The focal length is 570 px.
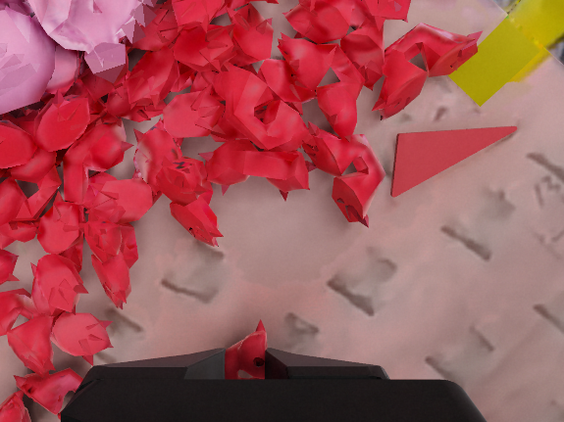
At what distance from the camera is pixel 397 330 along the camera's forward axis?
0.188 m

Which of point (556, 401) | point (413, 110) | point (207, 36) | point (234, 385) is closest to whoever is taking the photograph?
point (234, 385)

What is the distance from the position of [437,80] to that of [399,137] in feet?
0.067

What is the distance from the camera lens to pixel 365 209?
16.9 centimetres

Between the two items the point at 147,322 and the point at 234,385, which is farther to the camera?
the point at 147,322

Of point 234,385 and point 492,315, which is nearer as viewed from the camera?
point 234,385

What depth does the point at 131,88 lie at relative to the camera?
15.5 centimetres

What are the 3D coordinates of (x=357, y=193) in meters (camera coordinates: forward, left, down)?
(0.165, -0.022, -0.005)

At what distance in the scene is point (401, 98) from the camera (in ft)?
0.543

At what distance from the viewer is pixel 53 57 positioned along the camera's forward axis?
141 mm

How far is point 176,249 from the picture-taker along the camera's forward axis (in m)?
0.180

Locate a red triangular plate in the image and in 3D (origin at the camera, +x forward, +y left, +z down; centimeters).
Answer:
(419, 155), at (17.5, -4.1, -1.7)

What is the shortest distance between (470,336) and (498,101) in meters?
0.075

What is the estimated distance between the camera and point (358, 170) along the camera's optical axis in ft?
0.565

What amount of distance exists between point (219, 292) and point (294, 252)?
0.028 metres

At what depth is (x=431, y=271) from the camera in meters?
0.184

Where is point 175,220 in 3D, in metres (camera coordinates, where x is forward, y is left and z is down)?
(0.178, 0.034, 0.003)

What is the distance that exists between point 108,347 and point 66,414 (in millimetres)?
88
